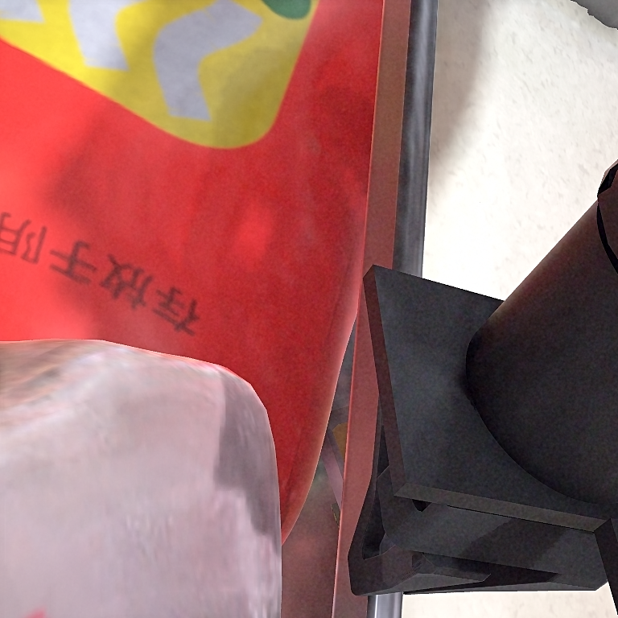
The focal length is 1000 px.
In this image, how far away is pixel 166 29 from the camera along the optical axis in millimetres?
437

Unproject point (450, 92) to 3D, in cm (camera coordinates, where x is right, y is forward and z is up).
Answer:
(6.1, 43.1, 9.3)

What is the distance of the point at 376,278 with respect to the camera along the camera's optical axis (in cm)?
25.8

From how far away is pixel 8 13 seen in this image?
1.339 ft

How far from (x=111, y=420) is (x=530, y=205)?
10.27 inches

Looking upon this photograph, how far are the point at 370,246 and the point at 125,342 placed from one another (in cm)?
10.4

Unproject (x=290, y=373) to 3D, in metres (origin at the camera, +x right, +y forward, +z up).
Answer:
(-0.008, 0.429, -0.028)

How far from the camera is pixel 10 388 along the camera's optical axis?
8.84 inches

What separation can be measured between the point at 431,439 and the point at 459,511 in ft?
0.06

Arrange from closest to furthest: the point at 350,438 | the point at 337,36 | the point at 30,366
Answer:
the point at 30,366 → the point at 350,438 → the point at 337,36

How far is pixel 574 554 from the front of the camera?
258mm

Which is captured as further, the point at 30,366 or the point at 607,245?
the point at 30,366

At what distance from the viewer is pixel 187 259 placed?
407 mm

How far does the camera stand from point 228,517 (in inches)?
11.05

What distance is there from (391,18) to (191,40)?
0.09 m

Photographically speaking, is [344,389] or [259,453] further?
[344,389]

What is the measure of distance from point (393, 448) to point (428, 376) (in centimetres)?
2.4

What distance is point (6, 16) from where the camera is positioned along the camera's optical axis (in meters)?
0.41

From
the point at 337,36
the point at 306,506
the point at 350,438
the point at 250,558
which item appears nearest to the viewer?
the point at 250,558

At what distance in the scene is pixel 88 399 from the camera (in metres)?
0.23

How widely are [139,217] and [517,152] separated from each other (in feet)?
0.56

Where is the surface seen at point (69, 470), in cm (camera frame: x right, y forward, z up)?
(-5.2, 21.8, -3.5)
